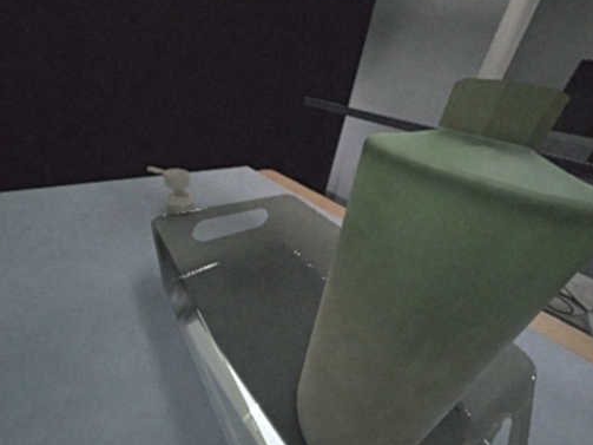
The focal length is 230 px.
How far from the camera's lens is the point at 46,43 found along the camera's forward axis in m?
0.888

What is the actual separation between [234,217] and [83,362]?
21.9 centimetres

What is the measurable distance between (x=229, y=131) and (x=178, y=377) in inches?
51.87

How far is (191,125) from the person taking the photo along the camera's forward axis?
1.164 metres

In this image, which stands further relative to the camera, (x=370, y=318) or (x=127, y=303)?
(x=127, y=303)

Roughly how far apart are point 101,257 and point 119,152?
1049 mm

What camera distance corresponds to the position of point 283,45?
1243 mm

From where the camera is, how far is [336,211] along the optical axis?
0.476 metres

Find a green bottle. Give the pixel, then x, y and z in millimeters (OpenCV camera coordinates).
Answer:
(445,239), at (39, 4, 54)

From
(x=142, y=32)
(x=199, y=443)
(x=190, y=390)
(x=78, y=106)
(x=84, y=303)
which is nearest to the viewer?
(x=199, y=443)

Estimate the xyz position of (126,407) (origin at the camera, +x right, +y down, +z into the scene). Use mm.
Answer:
(-101, 113, 162)

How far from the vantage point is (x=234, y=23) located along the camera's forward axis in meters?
1.058

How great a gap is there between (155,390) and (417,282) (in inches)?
7.47

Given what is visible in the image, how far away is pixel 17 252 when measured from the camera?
0.862 ft

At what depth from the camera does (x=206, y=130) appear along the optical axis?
123.2cm

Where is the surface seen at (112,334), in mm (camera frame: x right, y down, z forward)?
(-137, 84, 200)

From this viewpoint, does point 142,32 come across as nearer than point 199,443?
No

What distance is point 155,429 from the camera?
15.4cm
